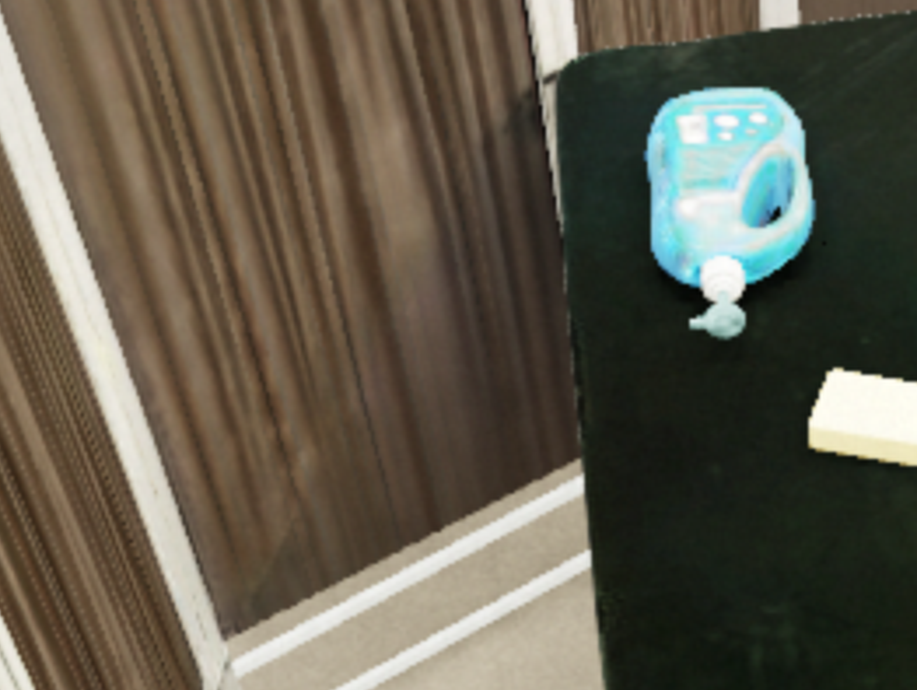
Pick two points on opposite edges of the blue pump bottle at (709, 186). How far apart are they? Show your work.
Real size ≈ 13.6 cm
Edges: (651, 190), (808, 182)
Size in pixels = √((808 − 651)² + (190 − 182)²) = 157 px
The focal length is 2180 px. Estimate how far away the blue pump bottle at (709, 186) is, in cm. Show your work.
Depth = focal length × real size ÷ size in pixels = 2180 × 13.6 ÷ 157 = 188.8 cm
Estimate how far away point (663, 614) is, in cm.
160.7
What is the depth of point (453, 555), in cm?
250.4
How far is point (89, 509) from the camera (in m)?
1.94
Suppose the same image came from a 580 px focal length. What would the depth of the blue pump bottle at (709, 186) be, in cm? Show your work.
Depth = focal length × real size ÷ size in pixels = 580 × 13.6 ÷ 157 = 50.2 cm
